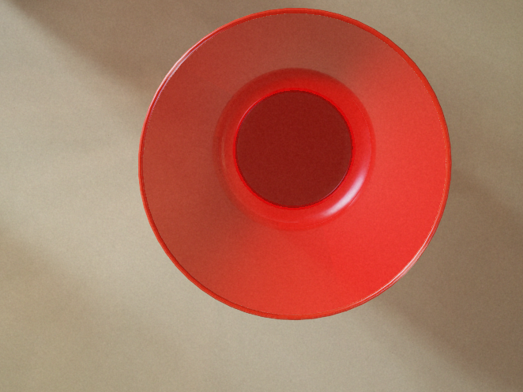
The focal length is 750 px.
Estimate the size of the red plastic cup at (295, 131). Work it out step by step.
Physical span ≈ 8.0 cm
Opposite edges: (295, 7), (295, 320)
Span in pixels = 320 - 7 = 313 px
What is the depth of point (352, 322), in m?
0.276
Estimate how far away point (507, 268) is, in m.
0.268
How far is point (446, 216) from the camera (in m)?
0.267
